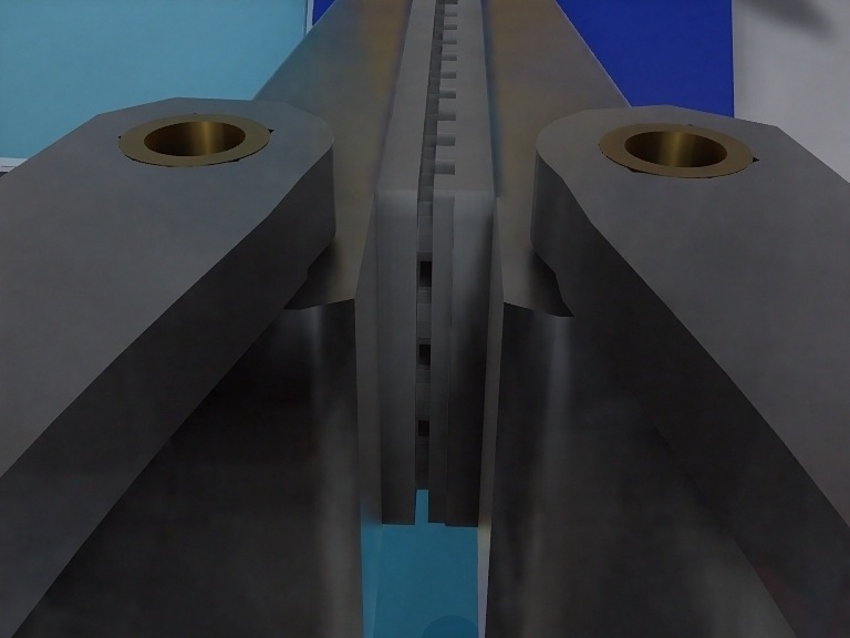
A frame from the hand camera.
To reach the spot at [688, 72], the hand has to go right.
For a straight-on approach to the spot at [728, 110], shift the end effector 32mm right and 7mm down.
To bring the tool in line with the spot at [297, 35], nudge it left.
